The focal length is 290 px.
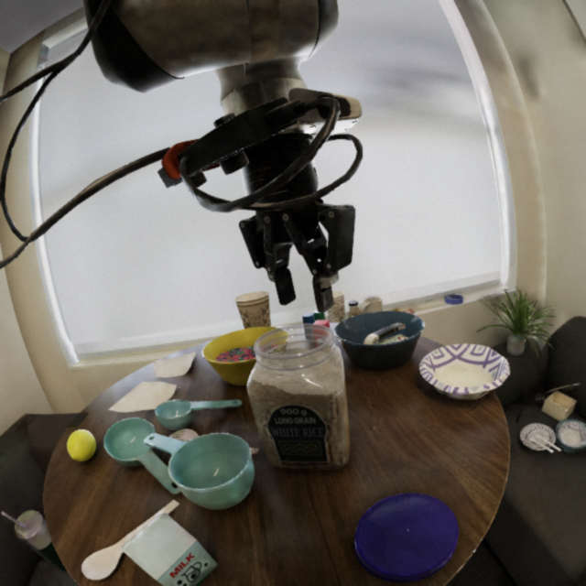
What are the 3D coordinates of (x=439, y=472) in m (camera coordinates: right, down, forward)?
(0.159, 0.195, 0.238)

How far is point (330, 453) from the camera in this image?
273 millimetres

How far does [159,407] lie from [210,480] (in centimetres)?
17.4

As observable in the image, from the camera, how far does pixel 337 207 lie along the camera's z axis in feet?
0.758

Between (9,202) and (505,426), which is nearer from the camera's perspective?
(505,426)

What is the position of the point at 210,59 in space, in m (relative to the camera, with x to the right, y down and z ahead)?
(-0.057, -0.161, 0.145)

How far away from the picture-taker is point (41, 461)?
0.701 metres

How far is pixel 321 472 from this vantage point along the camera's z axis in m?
0.283

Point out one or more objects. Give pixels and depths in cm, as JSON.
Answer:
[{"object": "purple blue lid", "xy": [411, 544], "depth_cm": 15.5}, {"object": "green plant", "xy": [518, 327], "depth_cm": 107.2}, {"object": "large teal measuring cup", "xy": [209, 472], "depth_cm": 28.8}, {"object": "patterned white bowl", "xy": [486, 367], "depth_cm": 38.6}, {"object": "small carton", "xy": [163, 560], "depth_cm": 13.0}, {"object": "rice jar", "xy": [277, 384], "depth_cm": 26.4}]

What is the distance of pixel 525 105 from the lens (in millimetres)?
1024

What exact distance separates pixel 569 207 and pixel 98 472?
2033mm

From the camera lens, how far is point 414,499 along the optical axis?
0.202m

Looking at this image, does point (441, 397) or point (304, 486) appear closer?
point (304, 486)

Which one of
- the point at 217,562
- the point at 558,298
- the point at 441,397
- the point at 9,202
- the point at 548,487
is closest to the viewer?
the point at 217,562

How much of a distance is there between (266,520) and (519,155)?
182.9cm

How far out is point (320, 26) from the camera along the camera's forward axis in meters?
0.133

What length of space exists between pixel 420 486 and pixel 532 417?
1.208m

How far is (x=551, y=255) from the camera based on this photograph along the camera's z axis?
1.186m
